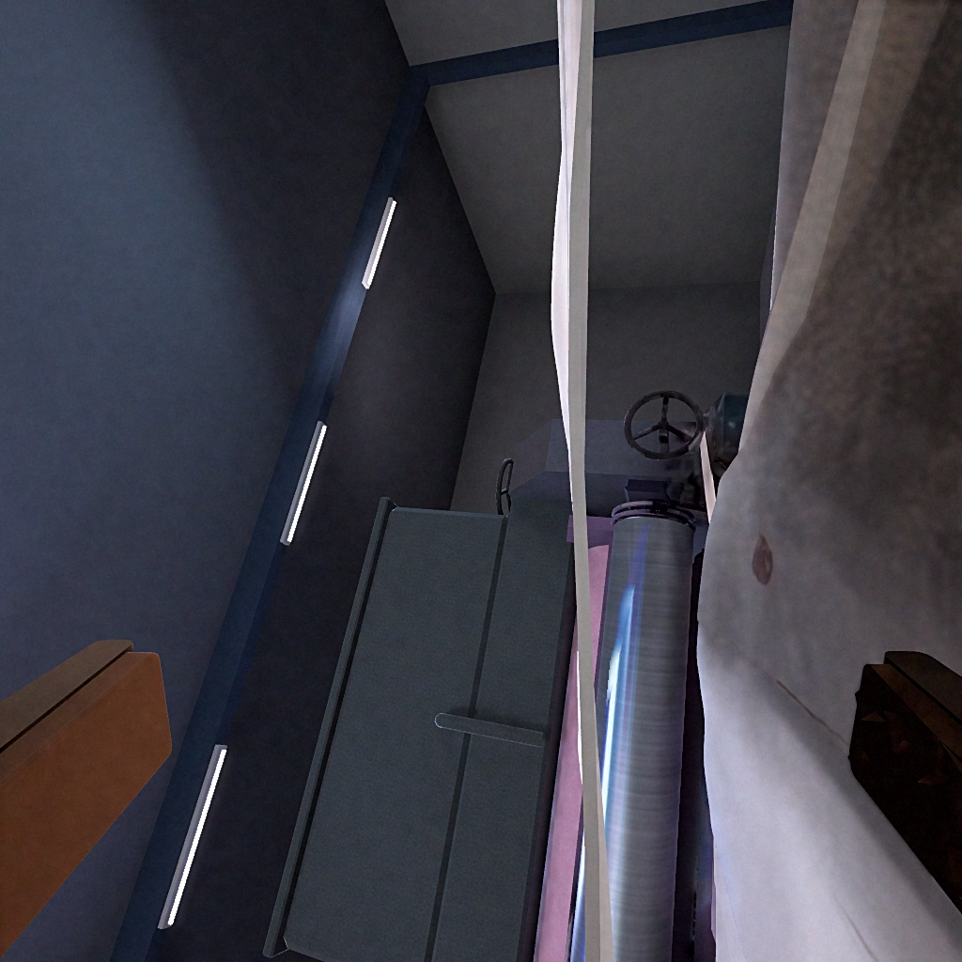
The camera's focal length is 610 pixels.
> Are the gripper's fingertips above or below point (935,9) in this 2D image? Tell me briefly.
In the 2D image, the gripper's fingertips are below point (935,9).
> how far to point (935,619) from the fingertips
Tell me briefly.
Point (935,619) lies roughly 5.3 inches from the fingertips.
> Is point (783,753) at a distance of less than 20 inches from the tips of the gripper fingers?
yes
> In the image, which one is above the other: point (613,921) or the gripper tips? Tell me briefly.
The gripper tips appear above point (613,921) in the image.
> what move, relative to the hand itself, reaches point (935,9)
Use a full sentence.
Reaching point (935,9) means the fingers travel 4.6 inches to the right, 5.0 inches up and 5.6 inches forward.
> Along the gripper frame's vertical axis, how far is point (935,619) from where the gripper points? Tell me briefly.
Shift 1.1 inches down.
